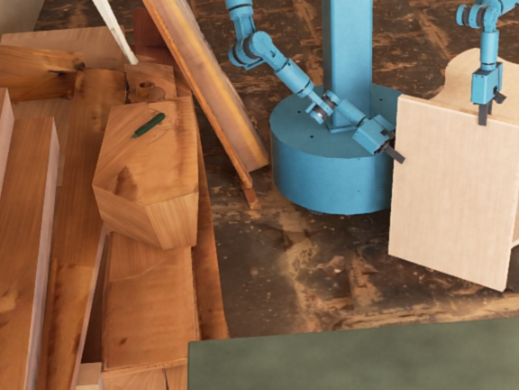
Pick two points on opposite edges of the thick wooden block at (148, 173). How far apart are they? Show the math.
Physical size ~ 27.5 cm
Edges: (93, 175), (198, 172)
Apparent size = sqrt((198 - 93)**2 + (175 - 172)**2) = 105 px
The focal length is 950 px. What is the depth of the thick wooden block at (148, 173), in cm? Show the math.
Distance from the camera = focal length * physical size / apparent size = 950 * 27.5 / 105 = 248.8 cm
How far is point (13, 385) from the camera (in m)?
1.932
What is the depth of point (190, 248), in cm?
248.6
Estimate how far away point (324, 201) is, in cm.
325.9
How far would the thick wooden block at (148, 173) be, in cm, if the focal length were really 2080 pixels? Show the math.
Distance from the camera = focal length * physical size / apparent size = 2080 * 27.5 / 105 = 544.8 cm
